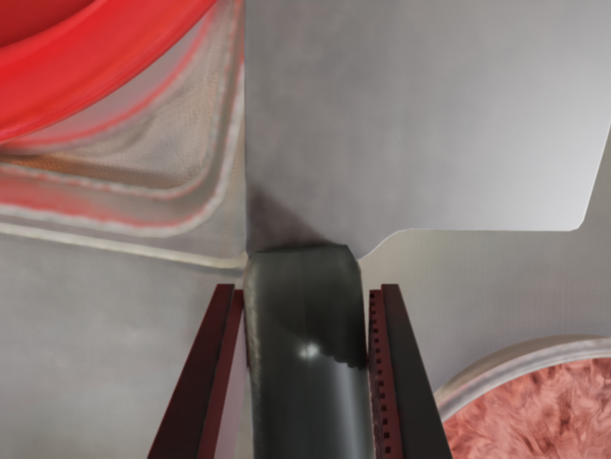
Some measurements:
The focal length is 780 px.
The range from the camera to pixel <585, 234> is 33.4 cm.
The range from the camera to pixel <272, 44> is 16.2 cm.
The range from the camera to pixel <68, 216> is 33.2 cm.
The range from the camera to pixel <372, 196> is 17.9 cm.
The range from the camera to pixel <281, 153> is 17.3 cm.
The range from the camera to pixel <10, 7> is 34.1 cm.
